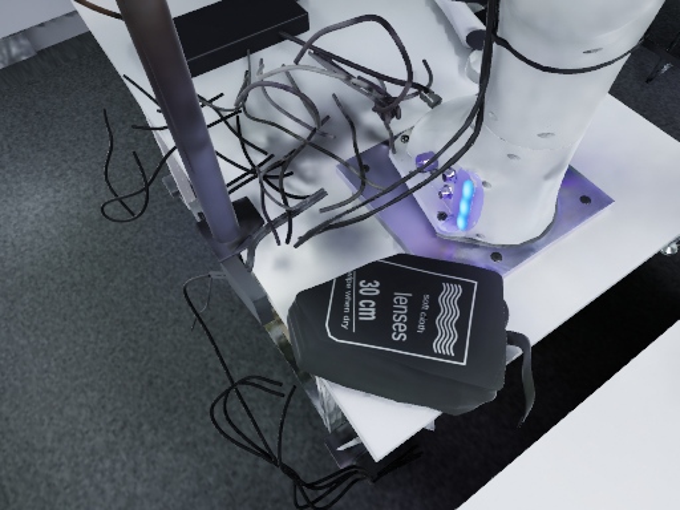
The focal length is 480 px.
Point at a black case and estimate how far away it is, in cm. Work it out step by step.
Position in the image: (458, 315)
Edge pixels: (293, 301), (531, 355)
Size in the image = √((531 - 293)² + (355 - 301)²) = 244 px
Actual size ≈ 24.9 cm
Distance from the camera = focal length · actual size / size in the image = 480 · 24.9 / 244 = 49.0 cm
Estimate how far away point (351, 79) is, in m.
0.616
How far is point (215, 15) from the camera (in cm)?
80.4
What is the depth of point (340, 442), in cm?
109.3
